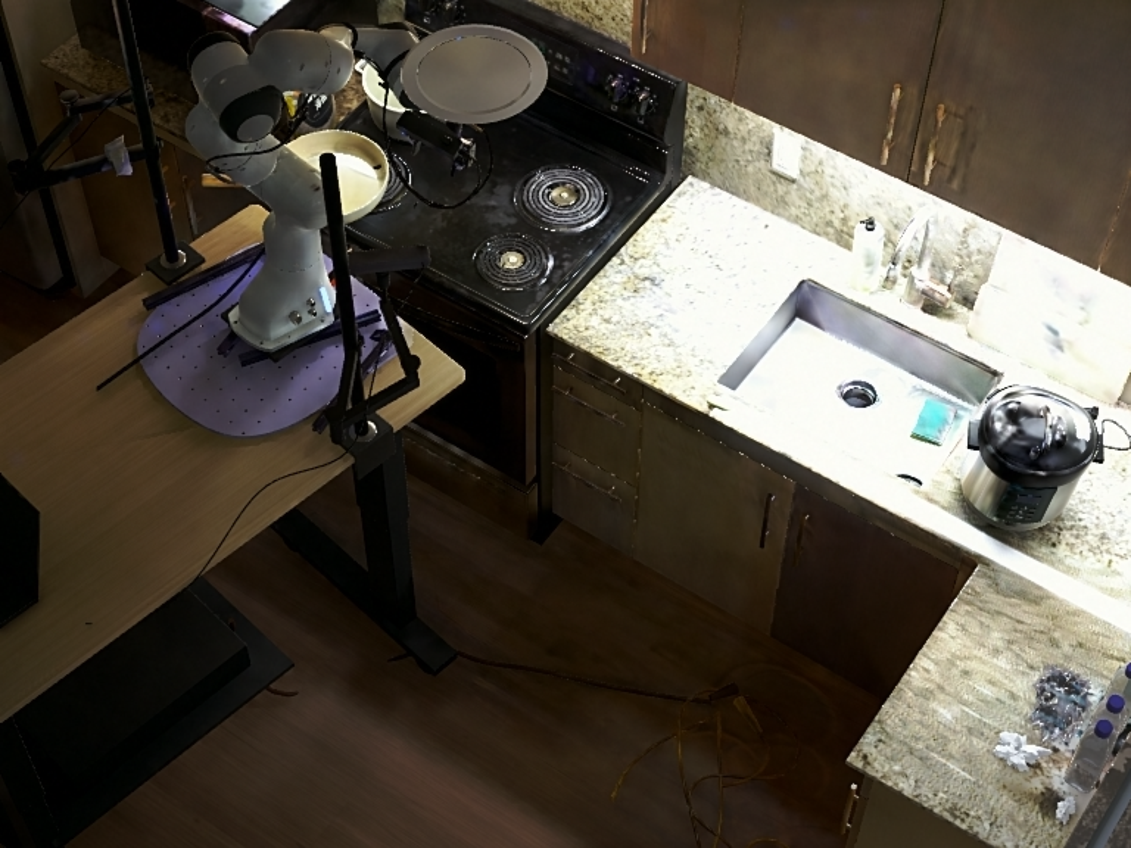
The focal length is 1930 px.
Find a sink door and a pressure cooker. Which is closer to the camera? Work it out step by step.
Sink door: at (713, 489), depth ~ 445.3 cm
Pressure cooker: at (1019, 435), depth ~ 388.9 cm
Compare the depths: 388.9 < 445.3
Closer: pressure cooker
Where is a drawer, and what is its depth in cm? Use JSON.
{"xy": [598, 418], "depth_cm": 454.1}
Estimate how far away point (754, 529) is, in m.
4.462
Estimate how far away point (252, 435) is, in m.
3.774
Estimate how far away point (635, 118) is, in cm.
447.7
